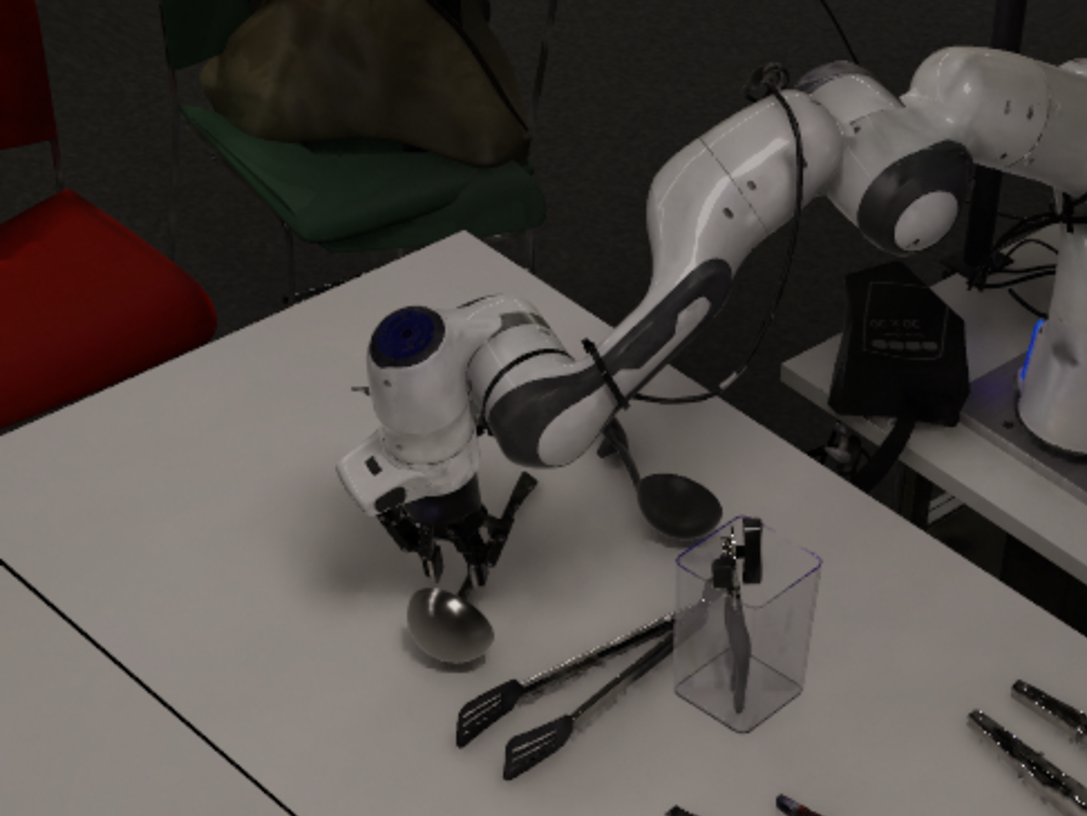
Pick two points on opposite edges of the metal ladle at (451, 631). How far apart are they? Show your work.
True span ~ 7.8 cm
Opposite edges: (432, 588), (464, 661)
Apparent span = sqrt((464 - 432)**2 + (661 - 588)**2) = 80 px
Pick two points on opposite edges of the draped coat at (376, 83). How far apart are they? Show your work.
True span ~ 45.4 cm
Opposite edges: (201, 83), (518, 83)
Apparent span = 518 - 201 = 317 px
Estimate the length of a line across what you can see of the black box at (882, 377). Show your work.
True span ~ 14.9 cm
Opposite edges: (834, 371), (970, 389)
Apparent span = sqrt((970 - 834)**2 + (389 - 371)**2) = 137 px
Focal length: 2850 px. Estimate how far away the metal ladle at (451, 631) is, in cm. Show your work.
Depth = focal length * true span / apparent span = 2850 * 7.8 / 80 = 277.9 cm
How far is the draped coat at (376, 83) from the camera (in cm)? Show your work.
Depth = focal length * true span / apparent span = 2850 * 45.4 / 317 = 408.2 cm
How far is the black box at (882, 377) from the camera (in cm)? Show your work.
Depth = focal length * true span / apparent span = 2850 * 14.9 / 137 = 310.0 cm
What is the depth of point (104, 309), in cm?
368.9
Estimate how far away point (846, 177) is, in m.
2.625
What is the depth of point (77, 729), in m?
2.664
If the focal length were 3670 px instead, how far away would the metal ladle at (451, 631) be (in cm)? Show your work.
Depth = focal length * true span / apparent span = 3670 * 7.8 / 80 = 357.8 cm
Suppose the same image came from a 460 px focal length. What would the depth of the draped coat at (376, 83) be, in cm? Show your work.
Depth = focal length * true span / apparent span = 460 * 45.4 / 317 = 65.9 cm
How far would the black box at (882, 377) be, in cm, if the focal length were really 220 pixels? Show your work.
Depth = focal length * true span / apparent span = 220 * 14.9 / 137 = 23.9 cm
